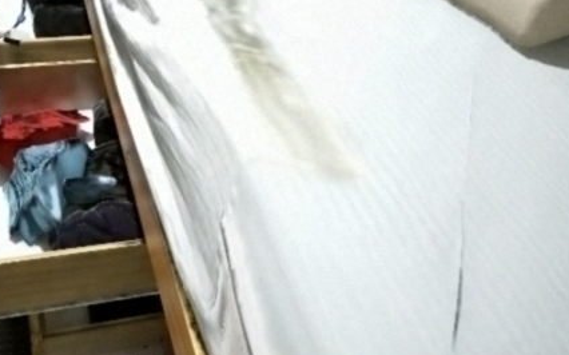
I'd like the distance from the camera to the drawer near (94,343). About 134.3 centimetres.
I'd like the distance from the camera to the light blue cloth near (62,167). About 130.1 centimetres.
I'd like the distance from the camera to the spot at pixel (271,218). About 63.2 centimetres.
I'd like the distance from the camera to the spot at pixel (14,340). About 172.5 centimetres.
